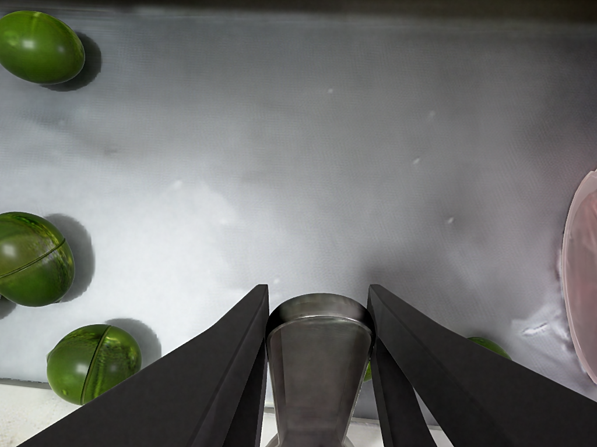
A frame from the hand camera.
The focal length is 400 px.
Distance from the green lime at (36, 50) to the silver metal citrus squeezer at (301, 344) (inches)? Number only.
10.8
Is the distance from the camera to the silver metal citrus squeezer at (301, 344) smaller than the distance from the camera to the green lime at (36, 50)? Reply YES or NO.
YES
What distance is there between pixel (39, 336) and pixel (262, 106) (inches)? Number only.
9.1
Could you check which is nearer to the camera, pixel (392, 310) or pixel (515, 76)?
pixel (392, 310)
Which one is closer up, pixel (291, 398) or pixel (262, 106)?
pixel (291, 398)
Please tell me the depth of pixel (39, 336) as seen from the camera. In inches, please. Number only.
11.2
Please tell me the depth of pixel (522, 139) as seen from the camera. In inches, please. Number only.
11.8
Estimate how far from the lens pixel (70, 66) is. In inches, please. Number only.
11.0
